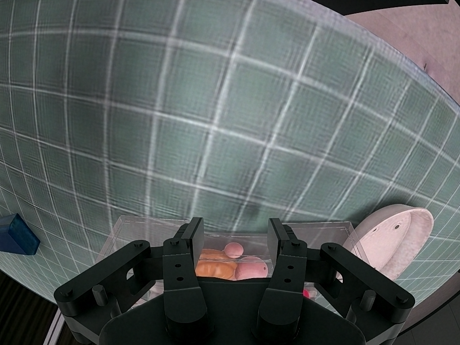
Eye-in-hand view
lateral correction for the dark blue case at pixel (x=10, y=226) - left
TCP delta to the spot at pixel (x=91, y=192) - left: 0.130 metres, up: 0.020 metres and forward: 0.024 metres
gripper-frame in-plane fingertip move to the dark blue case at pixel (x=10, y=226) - left: 0.300 metres and down: 0.037 metres
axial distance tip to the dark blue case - 0.023 metres
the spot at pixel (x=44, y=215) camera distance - 0.200 metres
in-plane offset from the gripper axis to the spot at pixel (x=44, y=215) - left: 0.230 metres and down: 0.018 metres
